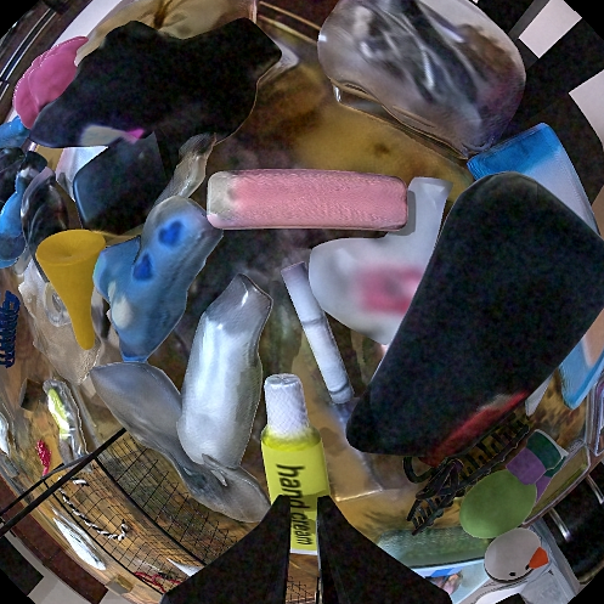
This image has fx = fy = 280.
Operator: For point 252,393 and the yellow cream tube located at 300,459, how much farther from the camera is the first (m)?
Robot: 0.072 m
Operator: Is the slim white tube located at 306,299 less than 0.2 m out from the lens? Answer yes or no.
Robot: yes
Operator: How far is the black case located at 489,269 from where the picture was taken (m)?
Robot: 0.061 m
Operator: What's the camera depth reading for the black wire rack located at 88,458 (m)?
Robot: 0.120 m
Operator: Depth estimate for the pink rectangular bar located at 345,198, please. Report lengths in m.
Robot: 0.115 m
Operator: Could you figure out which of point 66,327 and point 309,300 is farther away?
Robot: point 66,327
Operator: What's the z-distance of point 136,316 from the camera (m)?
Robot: 0.125 m
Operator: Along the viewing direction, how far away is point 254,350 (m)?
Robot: 0.138 m
